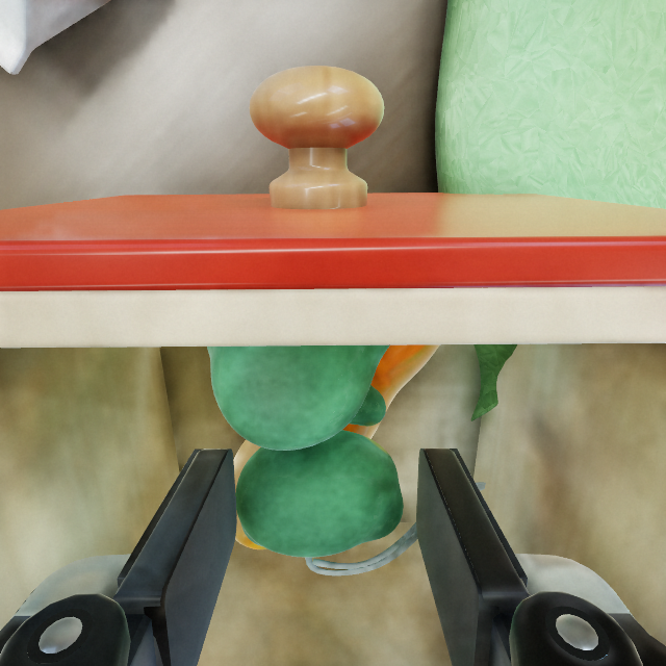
What's the range from the camera to the spot at pixel column 203, row 495 in cm? 7.2
what is distance of the spot at pixel column 559, row 291 to the camera
Measure in cm. 4.3
The spot at pixel column 203, row 495 is how far from the spot at pixel column 559, row 291 in cm? 6.1
What's the range from the camera to the green toy near column 302, row 468 in cm? 9.6
what's the real distance the green toy near column 302, row 468 to the spot at pixel column 553, row 424
Measure in cm. 5.7
